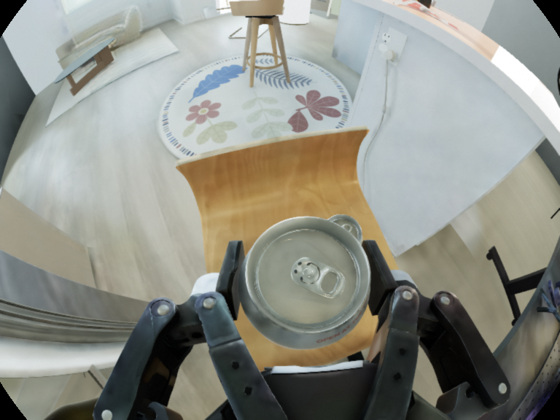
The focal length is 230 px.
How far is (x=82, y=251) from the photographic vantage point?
2.901 feet

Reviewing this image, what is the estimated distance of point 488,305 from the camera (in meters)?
0.85

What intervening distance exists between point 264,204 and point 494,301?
1.51 metres

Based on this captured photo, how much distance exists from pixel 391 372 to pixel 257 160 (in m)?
0.38

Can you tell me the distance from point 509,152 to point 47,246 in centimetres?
164.3

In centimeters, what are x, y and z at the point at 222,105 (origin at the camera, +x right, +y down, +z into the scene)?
(-41.7, -75.3, 147.5)

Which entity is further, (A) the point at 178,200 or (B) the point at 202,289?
(A) the point at 178,200

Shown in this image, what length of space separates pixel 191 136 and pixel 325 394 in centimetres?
149.4

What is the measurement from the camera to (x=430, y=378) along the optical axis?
705 mm

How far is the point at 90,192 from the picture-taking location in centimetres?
112.9

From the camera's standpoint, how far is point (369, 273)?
90 mm

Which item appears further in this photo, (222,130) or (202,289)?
(222,130)

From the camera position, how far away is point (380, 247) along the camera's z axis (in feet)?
1.34

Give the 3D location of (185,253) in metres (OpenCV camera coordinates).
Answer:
(-0.443, 0.204, 0.987)

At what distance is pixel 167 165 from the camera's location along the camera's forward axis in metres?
1.23

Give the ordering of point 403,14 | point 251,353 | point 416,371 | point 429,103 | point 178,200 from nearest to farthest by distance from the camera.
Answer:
point 251,353, point 403,14, point 429,103, point 416,371, point 178,200

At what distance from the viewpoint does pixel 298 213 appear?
44.5 centimetres
